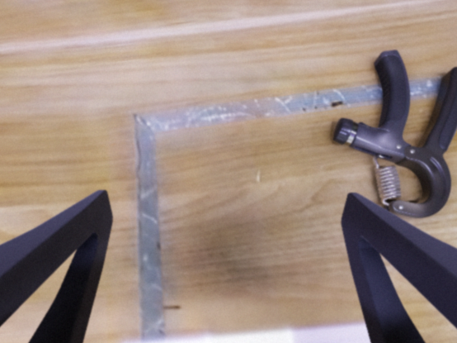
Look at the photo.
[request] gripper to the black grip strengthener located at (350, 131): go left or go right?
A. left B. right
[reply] B.
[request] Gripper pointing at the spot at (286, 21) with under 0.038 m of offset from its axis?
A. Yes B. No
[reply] B.
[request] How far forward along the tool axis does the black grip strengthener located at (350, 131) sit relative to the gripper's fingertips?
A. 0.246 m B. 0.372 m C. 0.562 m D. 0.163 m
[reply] D.
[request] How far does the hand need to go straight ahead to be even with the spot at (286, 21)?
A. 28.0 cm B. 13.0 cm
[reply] A.
